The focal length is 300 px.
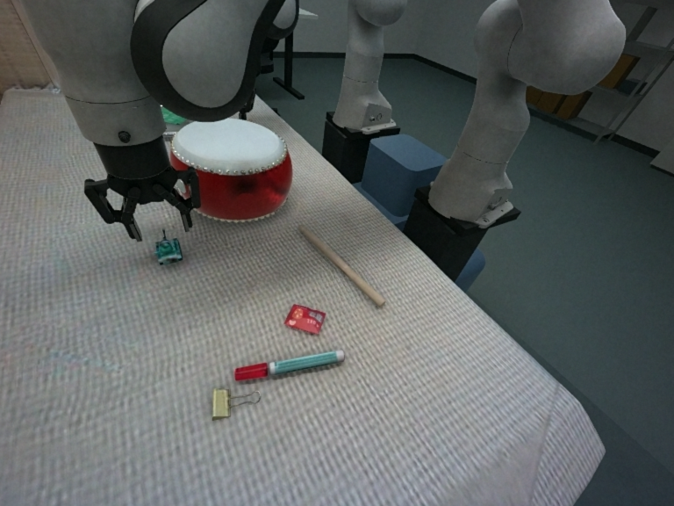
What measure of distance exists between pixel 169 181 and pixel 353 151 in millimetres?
711

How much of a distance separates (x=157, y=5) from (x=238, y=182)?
30.5 centimetres

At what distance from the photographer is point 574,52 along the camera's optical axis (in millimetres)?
416

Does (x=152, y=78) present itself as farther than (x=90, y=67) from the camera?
No

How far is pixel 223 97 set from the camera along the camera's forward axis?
273mm

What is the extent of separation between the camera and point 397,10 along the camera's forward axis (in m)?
0.725

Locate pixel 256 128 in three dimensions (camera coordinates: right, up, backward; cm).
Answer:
(-16.9, 26.1, -62.8)

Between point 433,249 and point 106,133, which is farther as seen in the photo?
point 433,249

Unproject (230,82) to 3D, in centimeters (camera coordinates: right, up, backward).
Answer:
(-9.5, 15.3, -26.7)

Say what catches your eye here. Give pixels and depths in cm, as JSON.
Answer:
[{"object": "red-capped marker", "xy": [287, 365], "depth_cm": 39.1}, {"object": "yellow binder clip", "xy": [221, 412], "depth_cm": 35.0}, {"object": "small red packet", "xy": [307, 324], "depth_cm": 44.9}, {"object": "wooden drumstick", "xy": [314, 241], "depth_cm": 57.5}]

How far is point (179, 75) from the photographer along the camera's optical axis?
0.809 feet

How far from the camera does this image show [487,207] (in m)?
0.680

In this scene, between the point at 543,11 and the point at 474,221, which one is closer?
the point at 543,11

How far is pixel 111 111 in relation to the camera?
1.023 ft

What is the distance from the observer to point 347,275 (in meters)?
0.528

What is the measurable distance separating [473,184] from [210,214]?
1.775ft

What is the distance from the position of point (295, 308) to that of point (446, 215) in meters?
0.424

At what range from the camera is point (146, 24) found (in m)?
0.230
